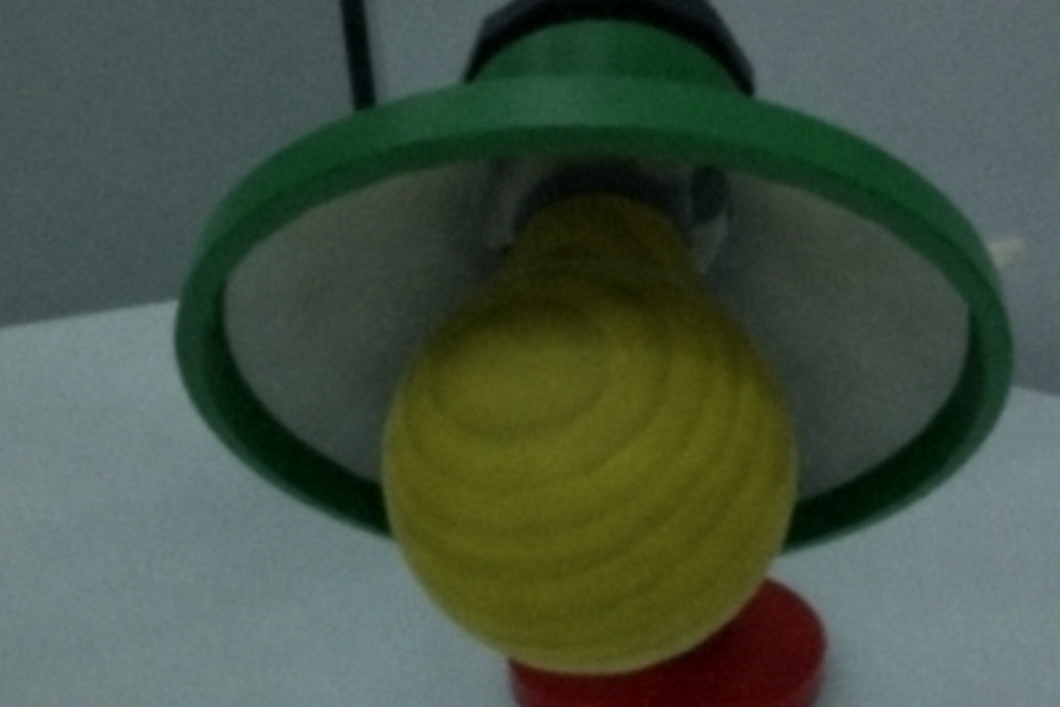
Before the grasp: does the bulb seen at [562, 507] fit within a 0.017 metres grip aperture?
no
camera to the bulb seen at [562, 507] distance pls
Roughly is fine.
approximately 0.08 metres
